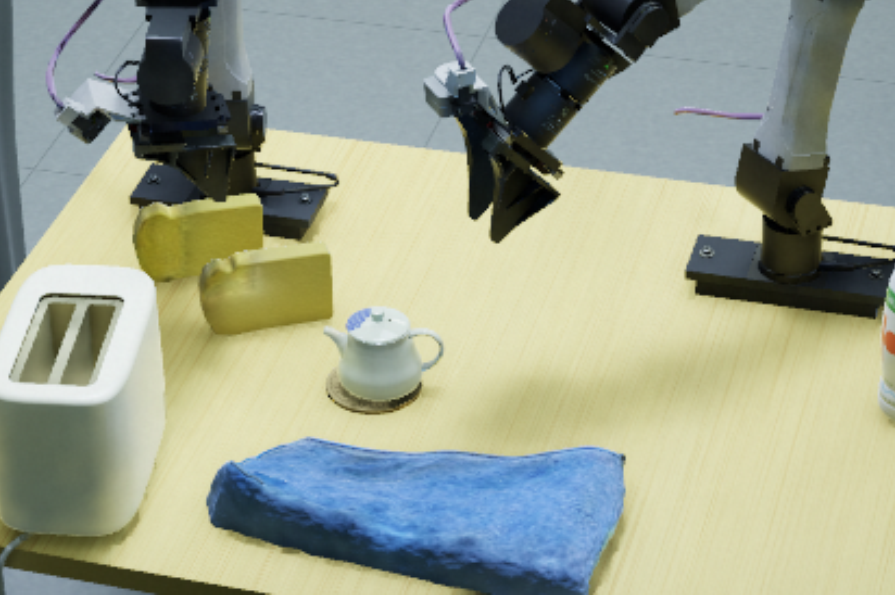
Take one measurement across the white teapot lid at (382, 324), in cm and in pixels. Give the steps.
True span ~ 6.4 cm
Opposite edges: (345, 324), (410, 324)
Span in the image = 410 - 345 = 65 px
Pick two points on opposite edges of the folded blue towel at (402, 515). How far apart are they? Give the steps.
True span ~ 38.4 cm
Opposite edges: (208, 509), (619, 522)
Span in the image = sqrt((619 - 208)**2 + (522 - 509)**2) = 411 px
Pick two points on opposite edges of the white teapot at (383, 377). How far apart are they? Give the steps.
True span ~ 6.0 cm
Opposite edges: (383, 401), (384, 343)
Span in the image = sqrt((384 - 383)**2 + (401 - 343)**2) = 58 px
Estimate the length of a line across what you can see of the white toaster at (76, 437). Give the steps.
True span ~ 27.3 cm
Opposite edges: (76, 264), (76, 536)
Span in the image = 536 - 264 = 272 px
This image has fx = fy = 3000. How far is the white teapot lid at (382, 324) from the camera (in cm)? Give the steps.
Distance from the camera = focal length * true span / span in the image = 3000 * 6.4 / 65 = 295.4 cm
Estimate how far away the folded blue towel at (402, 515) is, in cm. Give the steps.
Distance from the camera = focal length * true span / span in the image = 3000 * 38.4 / 411 = 280.3 cm
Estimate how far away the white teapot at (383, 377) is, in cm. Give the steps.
Distance from the camera = focal length * true span / span in the image = 3000 * 6.0 / 58 = 310.3 cm
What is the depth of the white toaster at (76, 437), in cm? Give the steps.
Distance from the camera = focal length * true span / span in the image = 3000 * 27.3 / 272 = 301.1 cm
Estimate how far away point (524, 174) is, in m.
2.86
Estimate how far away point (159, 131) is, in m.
2.94
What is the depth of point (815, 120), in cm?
301.0
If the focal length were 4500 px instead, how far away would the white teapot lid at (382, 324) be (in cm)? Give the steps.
Distance from the camera = focal length * true span / span in the image = 4500 * 6.4 / 65 = 443.1 cm
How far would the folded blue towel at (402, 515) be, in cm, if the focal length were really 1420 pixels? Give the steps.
Distance from the camera = focal length * true span / span in the image = 1420 * 38.4 / 411 = 132.7 cm
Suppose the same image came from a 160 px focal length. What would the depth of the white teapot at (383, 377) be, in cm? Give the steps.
Distance from the camera = focal length * true span / span in the image = 160 * 6.0 / 58 = 16.6 cm
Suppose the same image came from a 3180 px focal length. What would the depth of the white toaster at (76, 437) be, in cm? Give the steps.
Distance from the camera = focal length * true span / span in the image = 3180 * 27.3 / 272 = 319.2 cm
